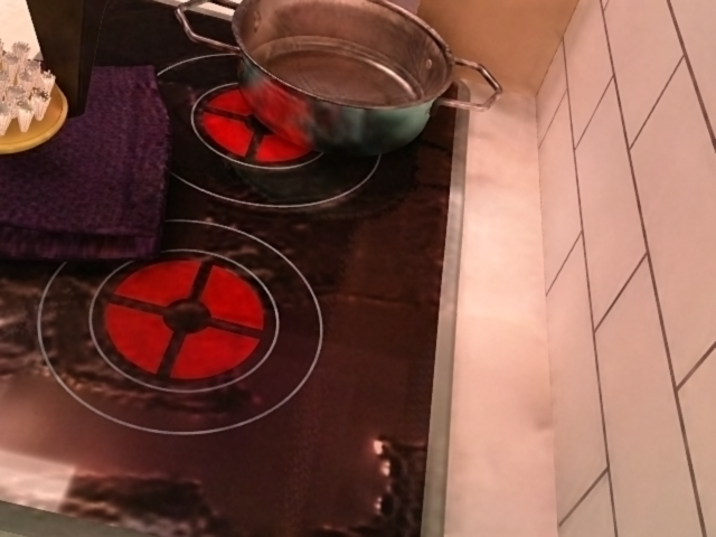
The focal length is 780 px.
If I'm looking through this camera, how far away is the metal pan at pixel (394, 65)?
Answer: 38.6 cm or so.
Verify: pixel (262, 482) has smaller depth from the camera than pixel (585, 86). Yes or no?
Answer: yes
Is pixel (657, 118) or is pixel (609, 510) the farther one from the camera?
Answer: Pixel (657, 118), it's more distant.
